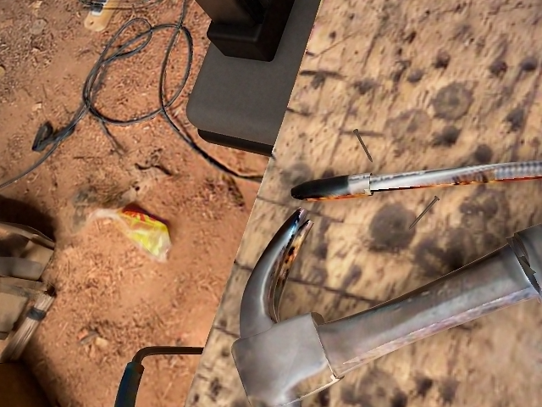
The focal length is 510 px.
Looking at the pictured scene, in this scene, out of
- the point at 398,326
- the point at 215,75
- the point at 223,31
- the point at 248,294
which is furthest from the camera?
the point at 215,75

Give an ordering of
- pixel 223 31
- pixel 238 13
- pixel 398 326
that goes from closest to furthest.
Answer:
pixel 398 326 < pixel 238 13 < pixel 223 31

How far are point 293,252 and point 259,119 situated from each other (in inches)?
30.66

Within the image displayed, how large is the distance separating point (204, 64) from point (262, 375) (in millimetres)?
978

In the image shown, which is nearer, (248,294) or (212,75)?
(248,294)

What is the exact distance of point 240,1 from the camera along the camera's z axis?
0.935m

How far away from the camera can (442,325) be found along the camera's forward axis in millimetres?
241

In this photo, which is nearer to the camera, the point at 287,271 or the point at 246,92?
the point at 287,271

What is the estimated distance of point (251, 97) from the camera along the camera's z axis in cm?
106.5

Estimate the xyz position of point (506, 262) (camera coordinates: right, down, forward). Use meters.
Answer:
(0.107, 0.027, 0.231)

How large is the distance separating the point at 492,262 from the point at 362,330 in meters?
0.069

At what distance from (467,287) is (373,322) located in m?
0.048

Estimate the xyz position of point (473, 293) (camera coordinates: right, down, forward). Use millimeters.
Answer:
(93, 42, 234)

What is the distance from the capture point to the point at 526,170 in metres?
0.256

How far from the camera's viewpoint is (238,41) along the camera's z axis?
1017mm

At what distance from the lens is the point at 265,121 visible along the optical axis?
1.037 m

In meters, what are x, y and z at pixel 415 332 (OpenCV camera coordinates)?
(0.069, 0.062, 0.244)

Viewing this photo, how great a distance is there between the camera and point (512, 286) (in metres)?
0.228

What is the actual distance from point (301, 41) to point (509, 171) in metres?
0.855

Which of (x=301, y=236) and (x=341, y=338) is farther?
(x=301, y=236)

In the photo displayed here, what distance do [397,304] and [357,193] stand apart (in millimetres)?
68

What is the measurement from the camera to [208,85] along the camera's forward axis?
1.119m

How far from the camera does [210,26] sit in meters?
1.047
